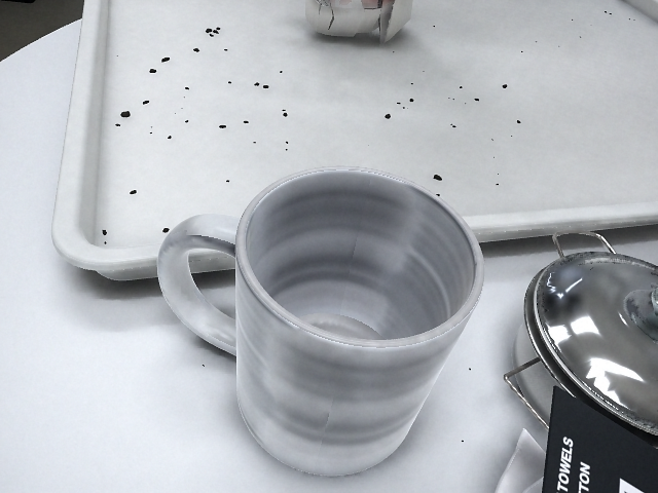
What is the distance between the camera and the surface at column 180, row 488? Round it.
Approximately 8 inches

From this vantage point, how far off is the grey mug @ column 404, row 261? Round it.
Approximately 8 inches

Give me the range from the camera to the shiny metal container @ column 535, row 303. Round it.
Approximately 9 inches

